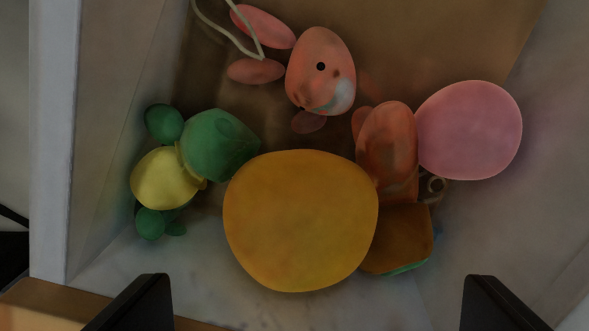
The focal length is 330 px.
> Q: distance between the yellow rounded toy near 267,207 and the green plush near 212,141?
About 1.3 in.
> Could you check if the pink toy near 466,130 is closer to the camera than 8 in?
Yes.
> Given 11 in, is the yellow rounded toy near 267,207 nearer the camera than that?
Yes.
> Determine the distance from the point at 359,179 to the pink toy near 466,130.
About 1.8 in.
